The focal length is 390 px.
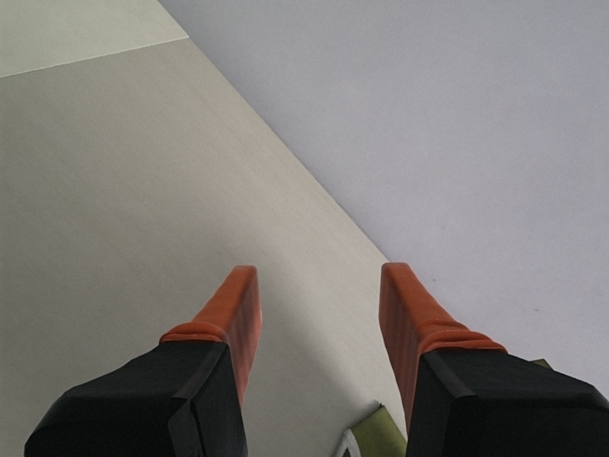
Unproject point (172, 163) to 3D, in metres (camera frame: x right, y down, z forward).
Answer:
(-0.177, -0.087, 0.518)

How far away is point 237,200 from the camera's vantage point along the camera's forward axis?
1.848 feet

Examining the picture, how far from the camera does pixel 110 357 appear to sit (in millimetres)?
364

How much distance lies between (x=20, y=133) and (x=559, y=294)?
78.3 centimetres

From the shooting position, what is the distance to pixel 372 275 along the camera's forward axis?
2.254 ft

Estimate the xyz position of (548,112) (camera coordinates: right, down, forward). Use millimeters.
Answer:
(322, -154, 511)

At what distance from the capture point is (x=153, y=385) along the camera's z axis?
63 mm

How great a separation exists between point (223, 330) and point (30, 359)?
1.084 ft

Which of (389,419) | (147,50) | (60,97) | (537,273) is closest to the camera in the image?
(60,97)

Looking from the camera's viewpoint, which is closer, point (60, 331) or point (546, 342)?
point (60, 331)

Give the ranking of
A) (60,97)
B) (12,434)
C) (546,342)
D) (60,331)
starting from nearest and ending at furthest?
(12,434) < (60,331) < (60,97) < (546,342)

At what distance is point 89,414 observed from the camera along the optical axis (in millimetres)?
55

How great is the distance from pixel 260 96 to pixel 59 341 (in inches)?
19.18

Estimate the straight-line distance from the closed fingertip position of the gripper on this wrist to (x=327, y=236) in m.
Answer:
0.531

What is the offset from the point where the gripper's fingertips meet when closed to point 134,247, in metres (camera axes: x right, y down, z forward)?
(-0.194, 0.001, 0.303)

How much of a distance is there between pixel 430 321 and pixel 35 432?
0.074 meters

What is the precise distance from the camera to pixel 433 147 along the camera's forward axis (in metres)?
0.596

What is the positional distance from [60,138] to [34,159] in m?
0.041

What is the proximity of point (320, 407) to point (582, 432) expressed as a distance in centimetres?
47.5

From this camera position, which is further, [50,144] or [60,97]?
[60,97]

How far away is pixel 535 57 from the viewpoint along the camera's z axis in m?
0.487

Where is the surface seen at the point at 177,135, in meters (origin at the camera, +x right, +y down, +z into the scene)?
(-0.179, -0.131, 0.547)

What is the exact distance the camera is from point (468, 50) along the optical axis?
512 mm

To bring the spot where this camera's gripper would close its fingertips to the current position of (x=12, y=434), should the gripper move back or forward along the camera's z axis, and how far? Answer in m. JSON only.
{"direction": "forward", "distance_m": 0.170}

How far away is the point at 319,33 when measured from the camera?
1.899ft

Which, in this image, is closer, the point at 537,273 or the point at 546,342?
the point at 537,273

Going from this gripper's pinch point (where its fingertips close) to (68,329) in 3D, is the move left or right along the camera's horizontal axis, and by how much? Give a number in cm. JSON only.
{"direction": "left", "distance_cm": 22.0}
